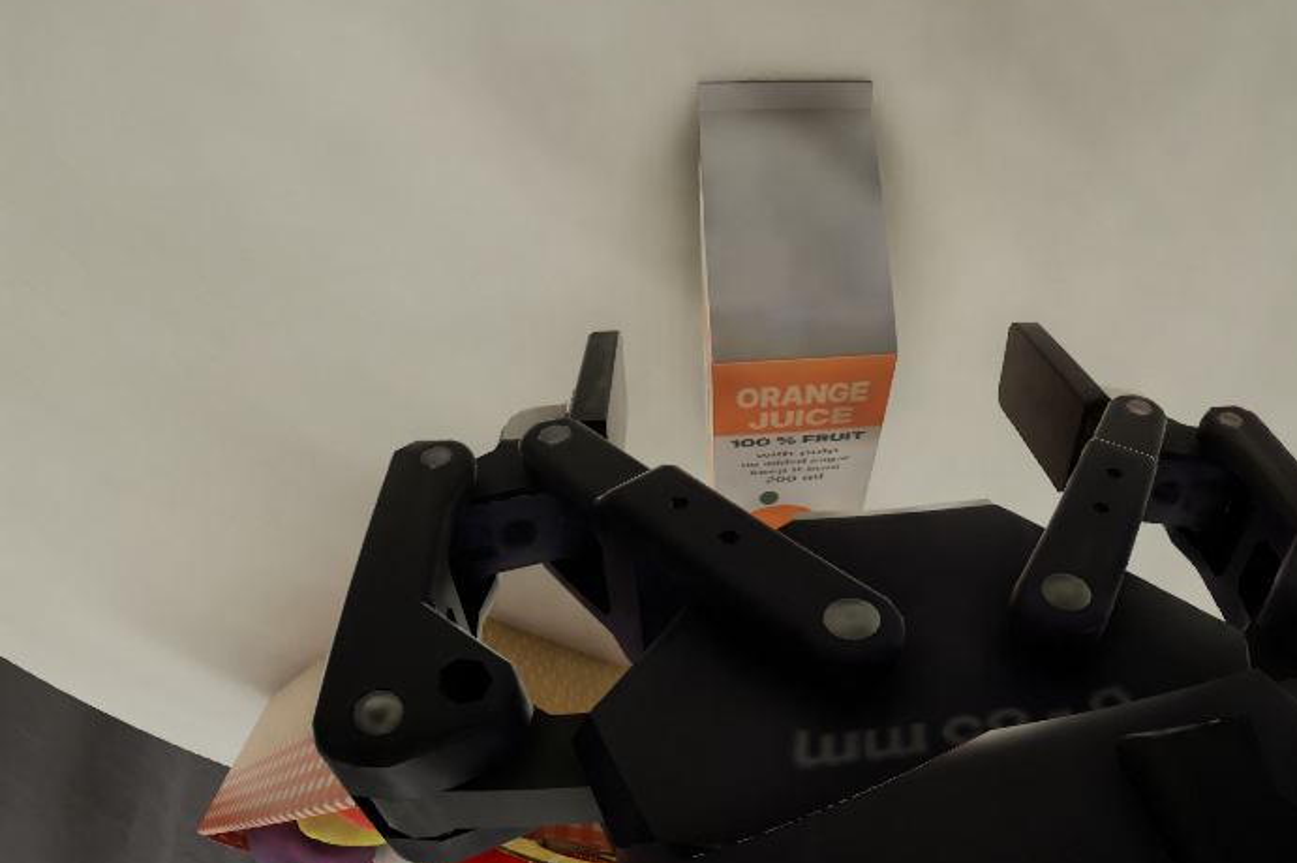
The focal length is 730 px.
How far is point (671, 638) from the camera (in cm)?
7.8
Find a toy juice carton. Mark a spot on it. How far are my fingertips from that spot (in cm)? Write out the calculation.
Where the fingertips would meet: at (812, 338), depth ≈ 17.0 cm
Toy juice carton: at (794, 342), depth ≈ 14.3 cm
Forward = object depth − fingertip depth = 14.3 − 17.0 = -2.7 cm
Right of the fingertips ≈ -0.7 cm
Down from the fingertips ≈ 0.1 cm
Total distance = √(forward² + right² + down²) = √((-2.7)² + (-0.7)² + 0.1²) = 2.8 cm
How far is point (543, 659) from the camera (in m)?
0.285
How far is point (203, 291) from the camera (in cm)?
16.8
